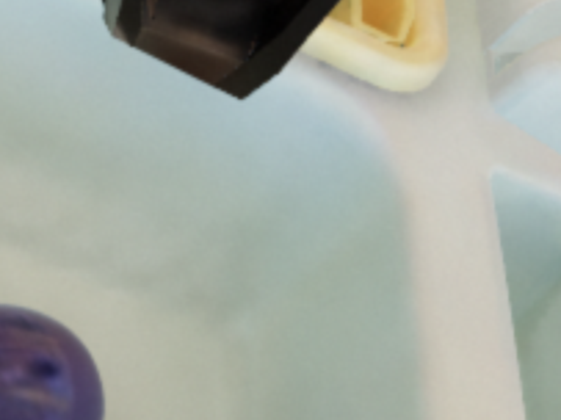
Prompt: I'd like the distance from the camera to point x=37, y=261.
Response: 51.6 cm.

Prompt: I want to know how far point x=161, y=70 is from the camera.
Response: 50.3 cm.

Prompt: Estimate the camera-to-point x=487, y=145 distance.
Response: 53.0 cm.

